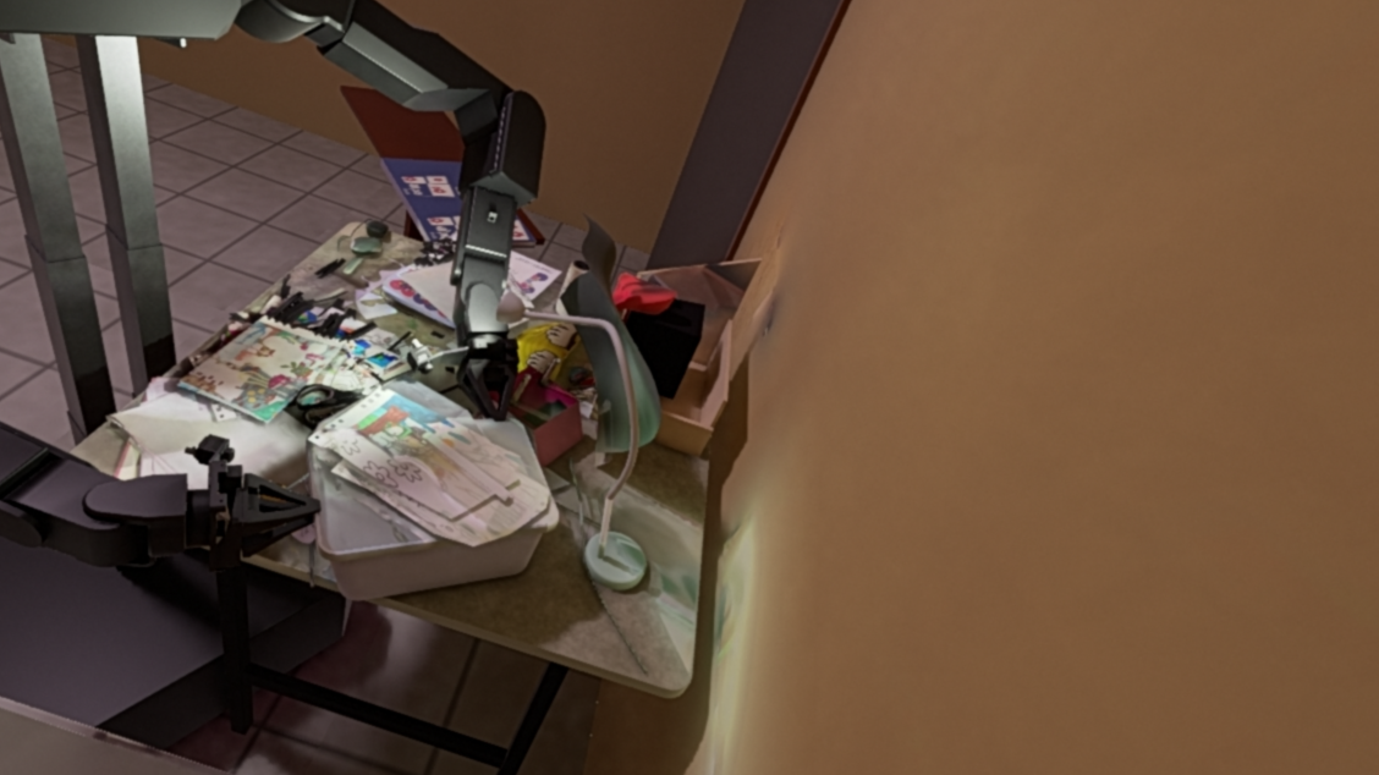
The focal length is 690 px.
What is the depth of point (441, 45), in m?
0.955
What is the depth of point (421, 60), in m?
0.922
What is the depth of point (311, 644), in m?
1.447
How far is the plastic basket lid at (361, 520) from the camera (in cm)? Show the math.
Physical size ≈ 8.5 cm
Endpoints: (332, 560), (379, 498)
Size in pixels = √((379 − 332)² + (560 − 498)²) = 78 px
Distance = focal length × physical size / size in pixels = 690 × 8.5 / 78 = 75.2 cm
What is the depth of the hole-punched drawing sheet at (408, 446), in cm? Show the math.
Physical size ≈ 20.6 cm
Endpoints: (346, 412), (494, 493)
Size in pixels = √((494 − 346)² + (493 − 412)²) = 169 px
Distance = focal length × physical size / size in pixels = 690 × 20.6 / 169 = 84.1 cm
